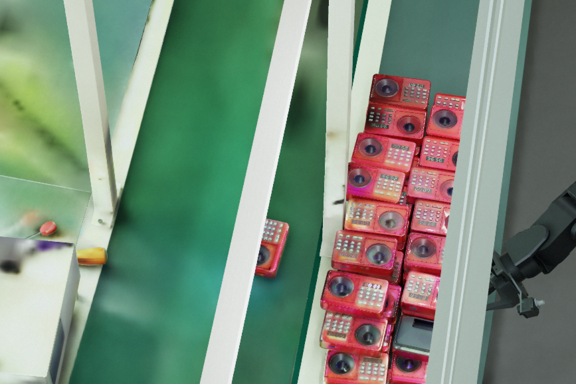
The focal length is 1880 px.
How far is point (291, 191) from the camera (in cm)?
363.2
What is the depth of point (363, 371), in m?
3.322
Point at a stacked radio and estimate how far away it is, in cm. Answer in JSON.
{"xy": [388, 222], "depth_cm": 343.4}
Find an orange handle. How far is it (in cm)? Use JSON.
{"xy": [99, 257], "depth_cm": 350.3}
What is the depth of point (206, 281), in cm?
351.6
